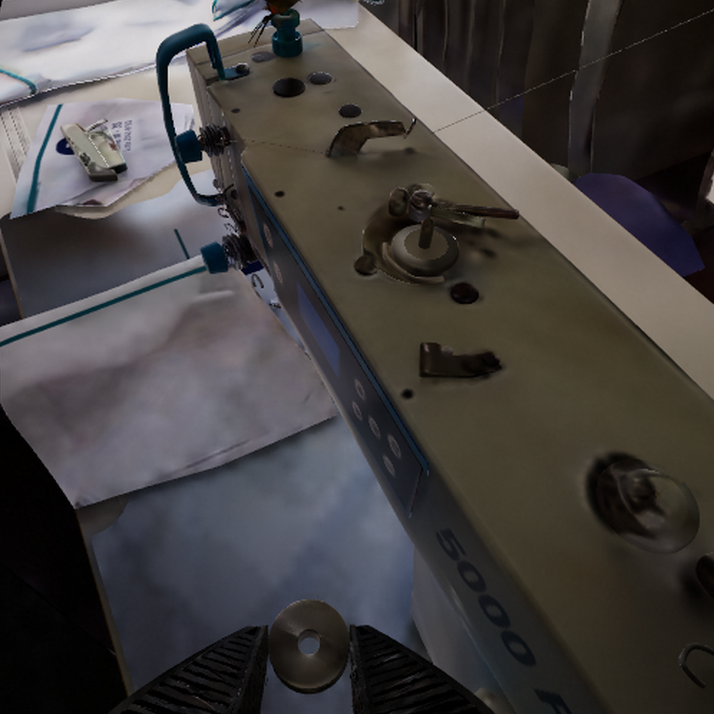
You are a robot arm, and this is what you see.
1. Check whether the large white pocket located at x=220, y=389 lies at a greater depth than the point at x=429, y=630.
yes
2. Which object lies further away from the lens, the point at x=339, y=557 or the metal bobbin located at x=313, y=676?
point at x=339, y=557
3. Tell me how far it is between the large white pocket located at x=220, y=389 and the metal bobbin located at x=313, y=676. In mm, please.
325
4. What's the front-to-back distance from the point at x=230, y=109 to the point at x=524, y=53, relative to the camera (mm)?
781
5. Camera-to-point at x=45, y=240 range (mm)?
559
